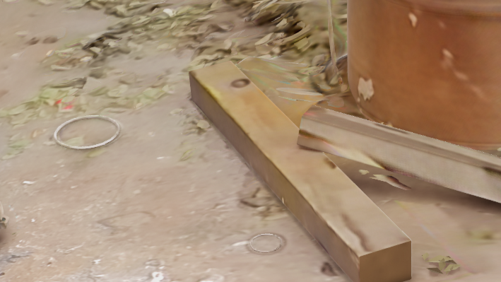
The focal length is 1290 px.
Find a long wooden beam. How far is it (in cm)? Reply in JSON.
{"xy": [356, 242], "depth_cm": 218.8}
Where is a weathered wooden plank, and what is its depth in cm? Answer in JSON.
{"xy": [439, 156], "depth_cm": 236.5}
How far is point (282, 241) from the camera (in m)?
2.358
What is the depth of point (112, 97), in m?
2.904
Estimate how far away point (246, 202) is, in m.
2.482
